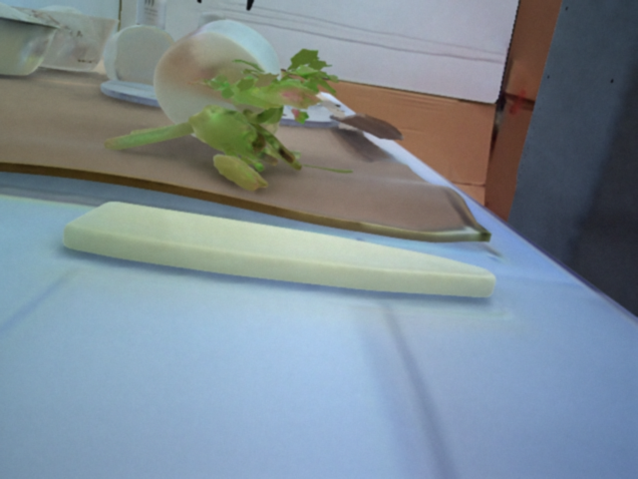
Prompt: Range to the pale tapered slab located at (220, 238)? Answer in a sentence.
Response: The pale tapered slab located at (220, 238) has a depth from the camera of 0.140 m.

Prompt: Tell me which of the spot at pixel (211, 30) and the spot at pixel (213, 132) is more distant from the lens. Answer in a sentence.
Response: Looking at the spot at pixel (211, 30) and the spot at pixel (213, 132), the one further back is the spot at pixel (211, 30).

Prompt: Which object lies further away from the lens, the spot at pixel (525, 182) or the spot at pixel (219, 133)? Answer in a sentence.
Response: In terms of distance to the camera, between the spot at pixel (525, 182) and the spot at pixel (219, 133) the larger belongs to the spot at pixel (525, 182).

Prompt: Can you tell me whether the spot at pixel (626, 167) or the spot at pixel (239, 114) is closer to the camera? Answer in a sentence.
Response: Comparing how far the spot at pixel (626, 167) and the spot at pixel (239, 114) are from the camera, the nearer is the spot at pixel (239, 114).

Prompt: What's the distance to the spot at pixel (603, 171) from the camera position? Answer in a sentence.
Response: Looking through the camera, the spot at pixel (603, 171) is about 0.539 m away.

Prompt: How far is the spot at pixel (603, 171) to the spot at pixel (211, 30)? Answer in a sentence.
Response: The real-world distance between the spot at pixel (603, 171) and the spot at pixel (211, 30) is approximately 0.424 m.

